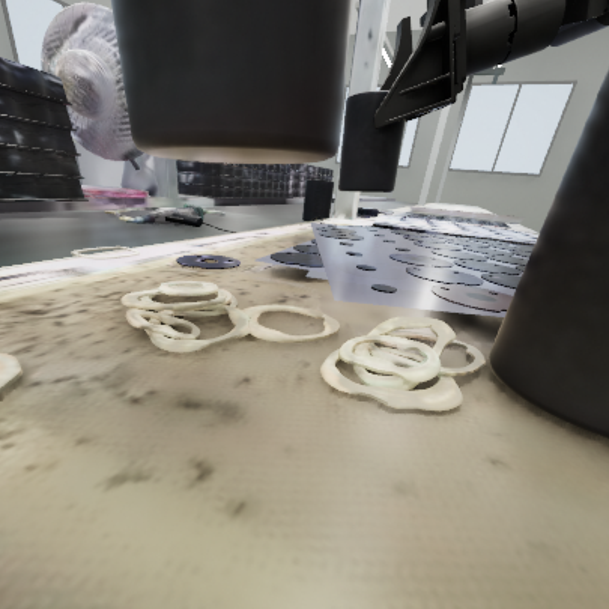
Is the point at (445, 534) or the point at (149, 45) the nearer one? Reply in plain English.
the point at (445, 534)
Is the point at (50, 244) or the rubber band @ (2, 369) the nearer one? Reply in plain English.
the rubber band @ (2, 369)
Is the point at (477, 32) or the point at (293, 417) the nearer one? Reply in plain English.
the point at (293, 417)
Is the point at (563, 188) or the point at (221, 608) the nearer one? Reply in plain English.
the point at (221, 608)
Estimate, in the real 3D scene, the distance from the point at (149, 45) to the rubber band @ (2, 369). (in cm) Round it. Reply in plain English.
About 10 cm.
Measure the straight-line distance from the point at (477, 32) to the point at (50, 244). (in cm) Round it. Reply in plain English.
It comes to 52 cm.
